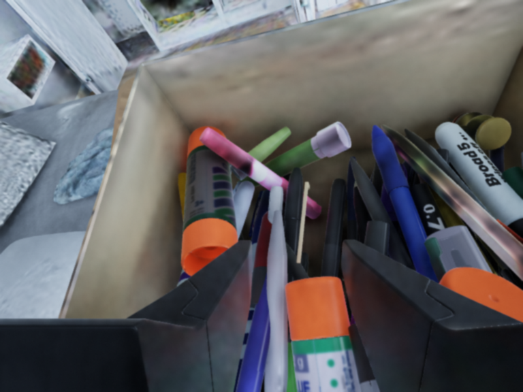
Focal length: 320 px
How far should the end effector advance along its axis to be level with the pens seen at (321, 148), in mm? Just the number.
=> 88
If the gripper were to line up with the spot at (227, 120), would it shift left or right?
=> left
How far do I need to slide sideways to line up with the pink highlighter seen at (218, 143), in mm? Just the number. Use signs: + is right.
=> -37
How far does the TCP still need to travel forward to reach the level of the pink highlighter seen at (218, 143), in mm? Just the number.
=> 76
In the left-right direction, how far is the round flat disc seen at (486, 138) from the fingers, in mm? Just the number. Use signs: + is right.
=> 104
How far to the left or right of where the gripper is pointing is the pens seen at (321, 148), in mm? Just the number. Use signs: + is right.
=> 20
